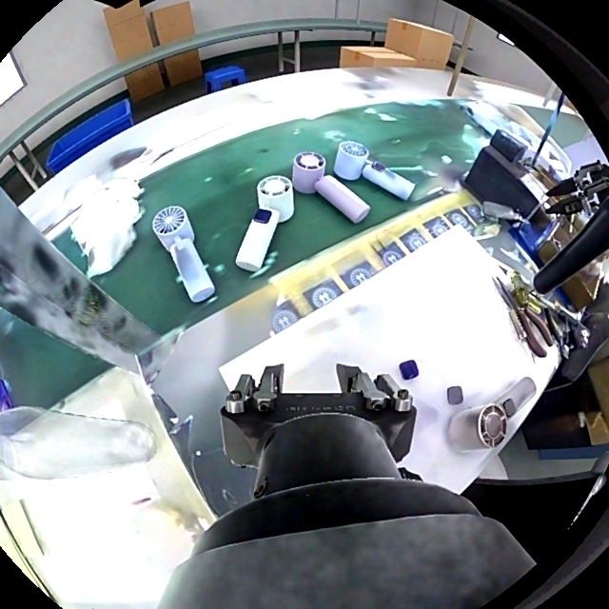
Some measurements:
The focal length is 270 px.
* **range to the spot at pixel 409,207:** 437 mm.
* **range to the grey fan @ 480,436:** 217 mm.
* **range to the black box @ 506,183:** 389 mm.
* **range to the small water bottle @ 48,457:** 103 mm.
